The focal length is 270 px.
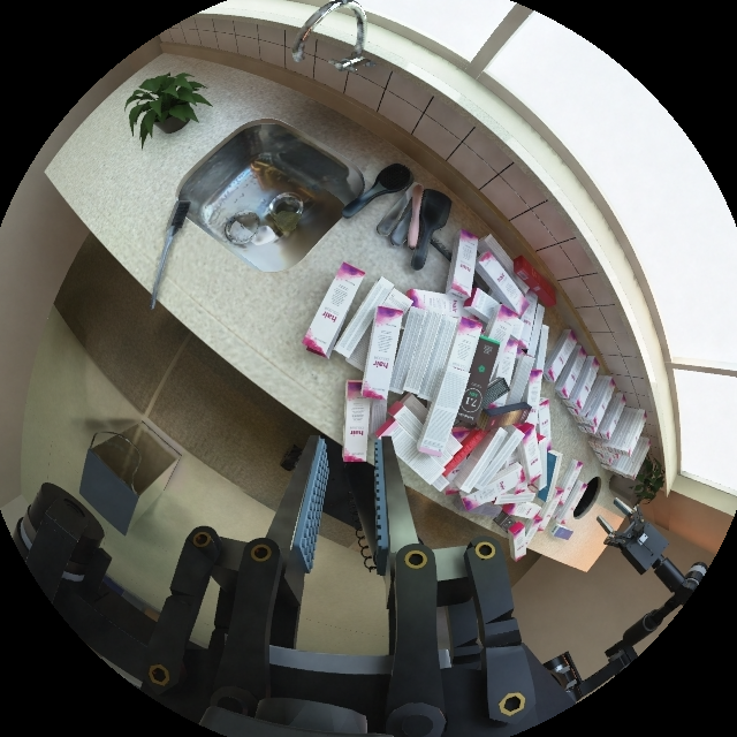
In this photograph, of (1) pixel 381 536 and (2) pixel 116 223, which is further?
(2) pixel 116 223

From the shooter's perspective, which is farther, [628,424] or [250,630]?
[628,424]

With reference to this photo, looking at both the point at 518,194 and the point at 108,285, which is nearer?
the point at 518,194

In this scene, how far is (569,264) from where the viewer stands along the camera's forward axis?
0.49 meters

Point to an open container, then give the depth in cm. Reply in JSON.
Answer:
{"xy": [119, 484], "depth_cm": 74.8}

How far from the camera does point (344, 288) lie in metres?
0.46

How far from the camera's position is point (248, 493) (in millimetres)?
1374

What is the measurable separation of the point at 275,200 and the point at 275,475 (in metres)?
1.34

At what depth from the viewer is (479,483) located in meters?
0.54

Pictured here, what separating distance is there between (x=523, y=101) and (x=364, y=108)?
0.36 m

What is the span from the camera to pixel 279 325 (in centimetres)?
50.3

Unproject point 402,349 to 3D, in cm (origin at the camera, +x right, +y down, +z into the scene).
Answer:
(6.2, -3.5, 49.5)

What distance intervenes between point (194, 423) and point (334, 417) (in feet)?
3.88

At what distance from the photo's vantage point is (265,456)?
137.8 cm

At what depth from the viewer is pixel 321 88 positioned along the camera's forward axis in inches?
15.86

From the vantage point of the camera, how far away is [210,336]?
476 millimetres

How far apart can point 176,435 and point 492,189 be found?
1.77 metres

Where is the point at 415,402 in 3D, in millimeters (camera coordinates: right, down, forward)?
(92, 67, 529)
